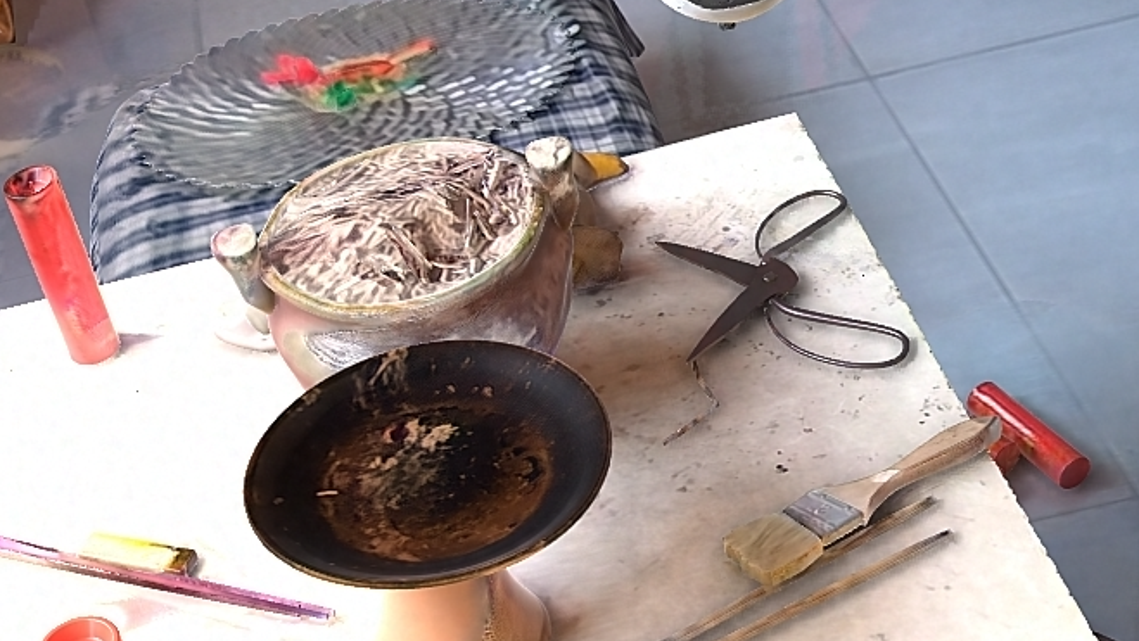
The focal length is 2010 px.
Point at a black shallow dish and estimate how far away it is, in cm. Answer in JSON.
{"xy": [344, 482], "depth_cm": 104.7}
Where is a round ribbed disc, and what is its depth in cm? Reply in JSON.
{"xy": [292, 128], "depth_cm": 210.1}
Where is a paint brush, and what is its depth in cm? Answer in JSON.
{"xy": [787, 539], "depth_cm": 110.8}
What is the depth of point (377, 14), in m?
2.282
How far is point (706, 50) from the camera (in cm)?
253.5
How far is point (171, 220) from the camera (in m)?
1.996
